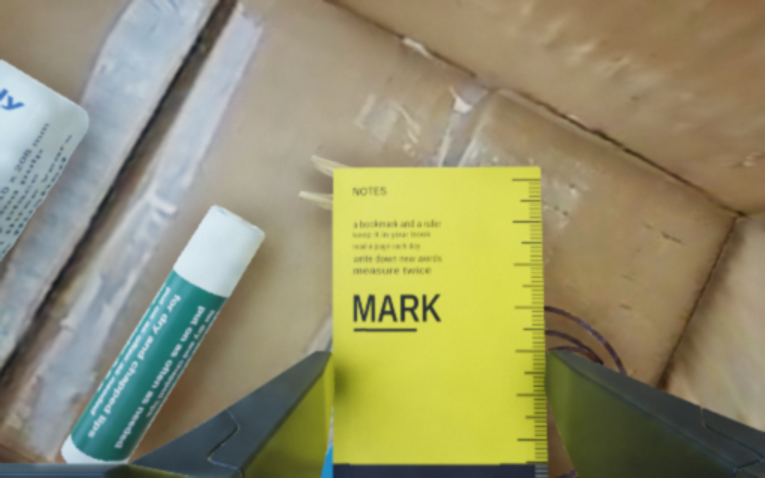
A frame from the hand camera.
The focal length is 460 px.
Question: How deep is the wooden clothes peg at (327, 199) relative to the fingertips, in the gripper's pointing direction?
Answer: 27 millimeters

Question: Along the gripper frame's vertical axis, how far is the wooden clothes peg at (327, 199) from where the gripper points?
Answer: up 37 millimeters

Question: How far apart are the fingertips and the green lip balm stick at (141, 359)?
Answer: 72 millimeters

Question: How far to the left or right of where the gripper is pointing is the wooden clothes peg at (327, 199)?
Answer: left 27 millimeters

